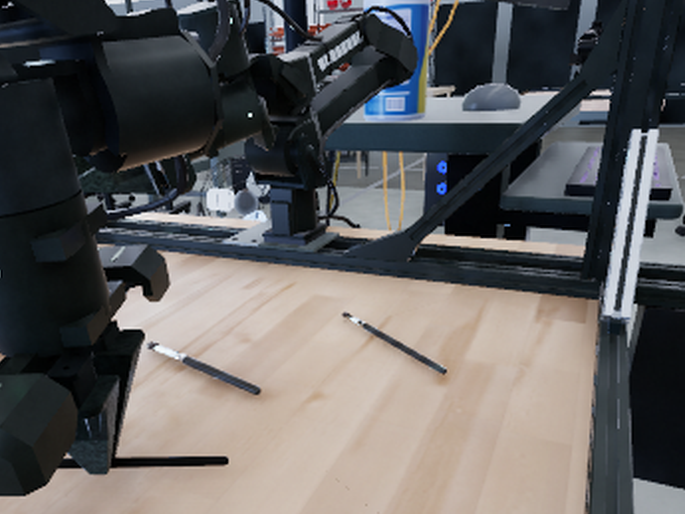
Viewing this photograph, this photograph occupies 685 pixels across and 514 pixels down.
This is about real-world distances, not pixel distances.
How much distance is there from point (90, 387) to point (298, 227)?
0.467 meters

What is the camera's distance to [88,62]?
244mm

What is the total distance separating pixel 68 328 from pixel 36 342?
15mm

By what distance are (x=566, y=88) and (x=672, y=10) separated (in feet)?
0.288

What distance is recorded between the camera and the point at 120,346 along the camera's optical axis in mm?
289

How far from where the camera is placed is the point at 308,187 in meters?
0.676

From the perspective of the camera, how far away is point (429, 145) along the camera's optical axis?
3.046ft

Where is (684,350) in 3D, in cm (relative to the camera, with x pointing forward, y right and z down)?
(55.2, 32.5, 9.4)

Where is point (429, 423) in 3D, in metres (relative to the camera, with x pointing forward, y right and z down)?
(0.372, 0.058, 0.115)

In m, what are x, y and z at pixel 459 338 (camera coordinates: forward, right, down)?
(0.497, 0.102, 0.075)

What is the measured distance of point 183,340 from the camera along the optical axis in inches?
19.79

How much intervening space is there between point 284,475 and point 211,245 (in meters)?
0.465

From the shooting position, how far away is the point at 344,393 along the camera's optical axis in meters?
0.409

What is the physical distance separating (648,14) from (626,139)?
0.313 feet

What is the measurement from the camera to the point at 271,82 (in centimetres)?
63.0

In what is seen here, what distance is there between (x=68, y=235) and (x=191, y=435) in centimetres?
18.5

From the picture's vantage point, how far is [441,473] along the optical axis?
32.2 centimetres

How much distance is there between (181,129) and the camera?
0.276 meters
